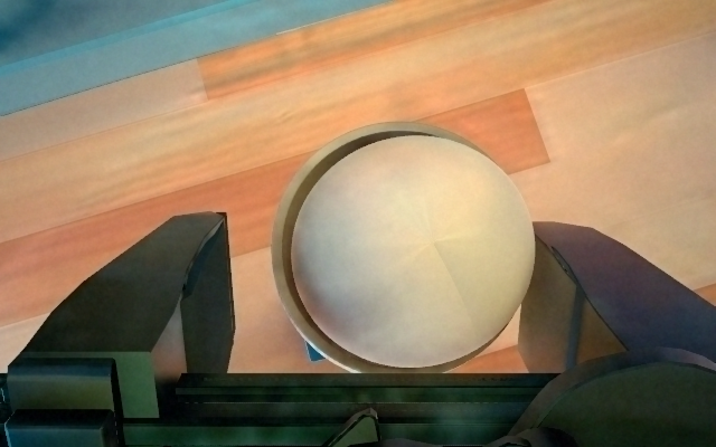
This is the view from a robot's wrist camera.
Q: Relative to the gripper, how far over to the left or right is point (702, 69)?
A: Right 127 millimeters.
Q: Relative to the gripper, how far over to the left or right is point (137, 209)?
A: Left 86 millimeters.
Q: Relative to the gripper, how far over to the left or right is point (8, 162)?
A: Left 135 millimeters.
Q: Along the approach direction, how far must the gripper still advance to reach point (8, 162)?
A: 131 millimeters.
Q: Is point (137, 209) beyond where the jaws end up after a 300 millimeters advance along their pointing direction?
A: Nope.
